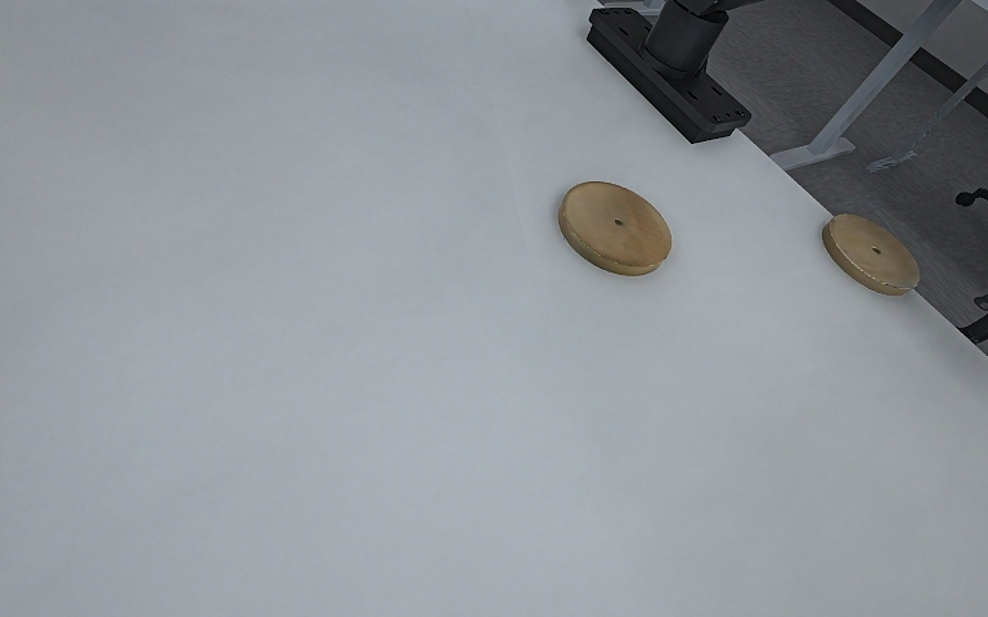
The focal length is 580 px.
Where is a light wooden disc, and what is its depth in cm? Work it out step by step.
Position in the image: (610, 217)
Edges: (562, 202), (667, 255)
Size in the image = √((667 - 562)² + (255 - 202)²) = 118 px
Physical size ≈ 8.9 cm
Distance from the camera = focal length · physical size / size in the image = 580 · 8.9 / 118 = 43.7 cm
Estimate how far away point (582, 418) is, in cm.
34.2
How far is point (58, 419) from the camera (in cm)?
26.2
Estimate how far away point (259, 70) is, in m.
0.450
